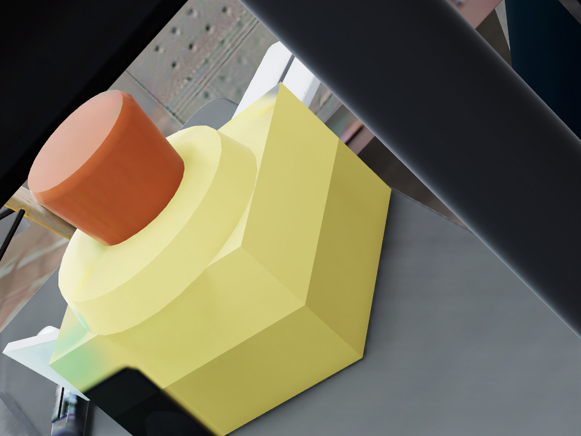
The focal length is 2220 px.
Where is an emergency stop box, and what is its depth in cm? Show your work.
Location: (185, 288)
Opposite edges: (60, 267), (380, 252)
Apparent size = sqrt((380 - 60)**2 + (267 - 252)**2) = 320 px
Physical size ~ 9.6 cm
Depth = focal length * physical size / apparent size = 2220 * 9.6 / 320 = 66.6 cm
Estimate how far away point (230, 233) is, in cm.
62.5
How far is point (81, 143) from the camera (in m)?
0.626
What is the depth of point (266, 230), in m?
0.629
